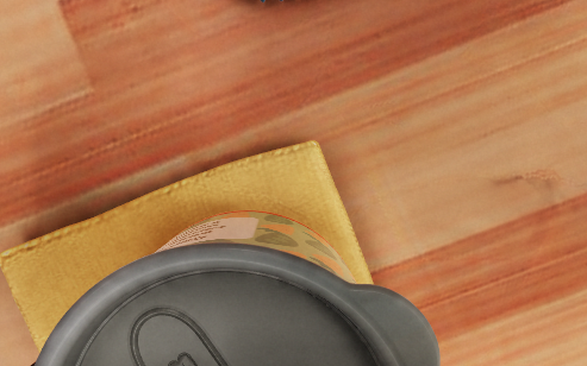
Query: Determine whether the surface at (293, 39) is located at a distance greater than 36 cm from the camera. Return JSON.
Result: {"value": false}
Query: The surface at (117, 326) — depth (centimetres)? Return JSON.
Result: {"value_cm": 7.6}
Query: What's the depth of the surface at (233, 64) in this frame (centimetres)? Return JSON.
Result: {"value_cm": 14.7}
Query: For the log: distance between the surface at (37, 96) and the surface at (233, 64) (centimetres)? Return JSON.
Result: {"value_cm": 6.5}
